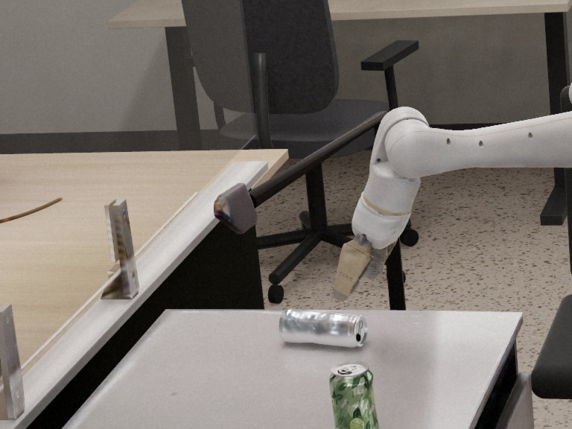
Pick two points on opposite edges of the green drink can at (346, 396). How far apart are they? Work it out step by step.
True size ≈ 6.0 cm
Edges: (331, 398), (373, 393)
Apparent size = √((373 − 331)² + (398 − 393)²) = 42 px
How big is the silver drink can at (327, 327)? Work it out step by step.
True size ≈ 14.2 cm
Edges: (279, 324), (367, 331)
Apparent size = √((367 − 279)² + (331 − 324)²) = 88 px
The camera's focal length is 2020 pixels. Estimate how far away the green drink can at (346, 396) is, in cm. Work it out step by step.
Distance = focal length × true size ÷ apparent size = 2020 × 6.0 ÷ 42 = 288.6 cm
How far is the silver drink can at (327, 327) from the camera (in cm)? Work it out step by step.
Distance = focal length × true size ÷ apparent size = 2020 × 14.2 ÷ 88 = 326.0 cm
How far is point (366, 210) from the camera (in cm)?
314.5
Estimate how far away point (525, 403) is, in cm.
329.0
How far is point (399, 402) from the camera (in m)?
3.009
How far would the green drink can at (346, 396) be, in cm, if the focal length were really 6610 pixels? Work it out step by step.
Distance = focal length × true size ÷ apparent size = 6610 × 6.0 ÷ 42 = 944.3 cm
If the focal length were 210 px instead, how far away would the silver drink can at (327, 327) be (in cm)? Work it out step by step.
Distance = focal length × true size ÷ apparent size = 210 × 14.2 ÷ 88 = 33.9 cm
